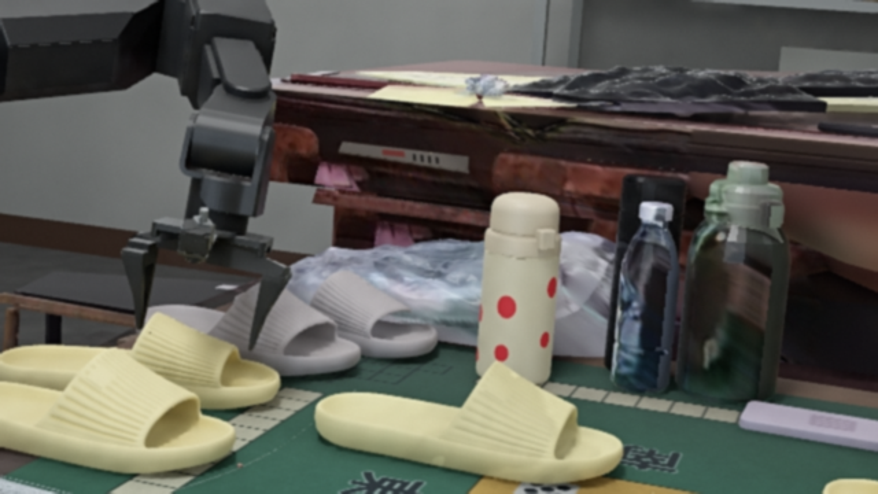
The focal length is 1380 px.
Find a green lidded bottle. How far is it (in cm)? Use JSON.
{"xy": [740, 373], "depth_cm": 132.5}
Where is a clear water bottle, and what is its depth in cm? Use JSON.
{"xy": [635, 368], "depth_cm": 134.8}
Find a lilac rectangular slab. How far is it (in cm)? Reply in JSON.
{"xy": [822, 431], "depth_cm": 124.1}
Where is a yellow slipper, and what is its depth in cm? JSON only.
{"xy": [120, 432], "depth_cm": 104.9}
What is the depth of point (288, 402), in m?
1.254
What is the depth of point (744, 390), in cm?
132.9
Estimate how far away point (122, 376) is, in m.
1.087
